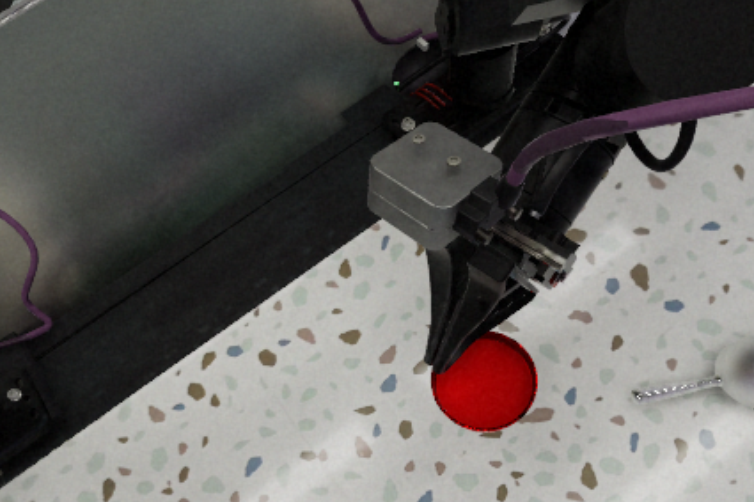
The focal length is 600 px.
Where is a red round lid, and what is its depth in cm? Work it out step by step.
Position in the image: (501, 392)
Endpoints: (445, 414), (530, 358)
Apparent span = sqrt((530 - 445)^2 + (414 - 358)^2) = 102 px
Physical span: about 6.4 cm
Depth = focal length * physical span / apparent span = 600 * 6.4 / 102 = 37.6 cm
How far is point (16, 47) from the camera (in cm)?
73.3
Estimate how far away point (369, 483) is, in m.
0.49
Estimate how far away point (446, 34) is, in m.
0.50
